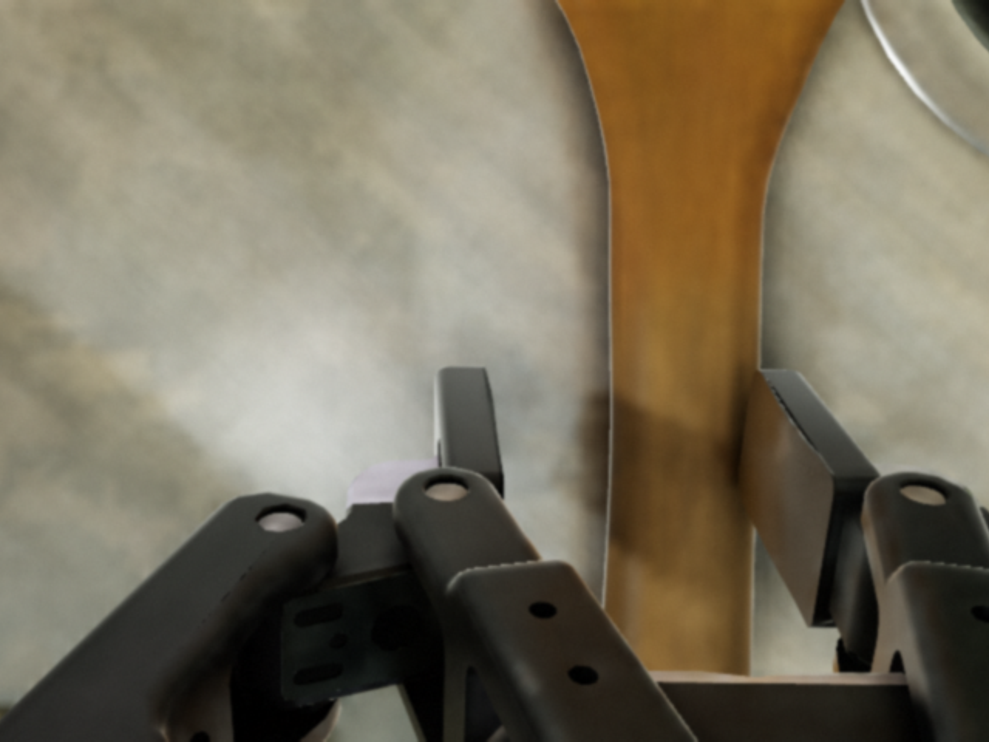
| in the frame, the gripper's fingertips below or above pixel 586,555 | Above. |
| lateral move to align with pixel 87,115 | Left by 8.4 centimetres. |
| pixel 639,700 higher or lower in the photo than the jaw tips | Lower. |
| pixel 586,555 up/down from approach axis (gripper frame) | Down by 2.8 centimetres. |
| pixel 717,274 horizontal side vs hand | Right. |
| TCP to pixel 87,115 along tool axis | 2.7 centimetres. |
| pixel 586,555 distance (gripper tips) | 2.9 centimetres. |
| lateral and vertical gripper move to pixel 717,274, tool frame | Right by 1.6 centimetres, up by 2.2 centimetres. |
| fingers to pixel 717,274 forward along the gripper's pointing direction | 0.7 centimetres. |
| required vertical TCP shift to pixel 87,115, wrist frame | Up by 4.2 centimetres. |
